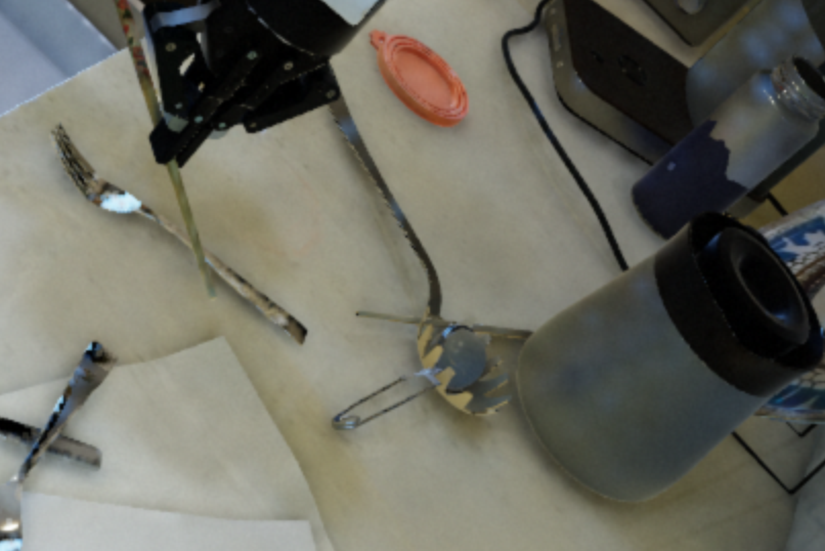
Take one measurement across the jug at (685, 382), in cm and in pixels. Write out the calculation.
Real size ≈ 13.6 cm
Endpoints: (610, 282), (726, 437)
Size in pixels = sqrt((726 - 610)^2 + (437 - 282)^2) = 194 px
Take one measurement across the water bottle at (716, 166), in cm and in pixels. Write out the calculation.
Real size ≈ 19.8 cm
Endpoints: (648, 227), (820, 73)
Size in pixels = sqrt((820 - 648)^2 + (227 - 73)^2) = 231 px
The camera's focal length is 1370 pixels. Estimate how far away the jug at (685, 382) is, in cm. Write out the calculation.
Depth = focal length * real size / size in pixels = 1370 * 13.6 / 194 = 96.0 cm
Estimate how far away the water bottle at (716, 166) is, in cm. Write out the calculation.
Depth = focal length * real size / size in pixels = 1370 * 19.8 / 231 = 117.4 cm
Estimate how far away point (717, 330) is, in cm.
88.7
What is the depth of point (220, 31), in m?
0.711
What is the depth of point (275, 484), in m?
0.797
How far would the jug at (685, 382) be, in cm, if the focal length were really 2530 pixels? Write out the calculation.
Depth = focal length * real size / size in pixels = 2530 * 13.6 / 194 = 177.4 cm
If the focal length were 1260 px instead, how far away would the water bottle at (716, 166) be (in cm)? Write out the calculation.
Depth = focal length * real size / size in pixels = 1260 * 19.8 / 231 = 108.0 cm
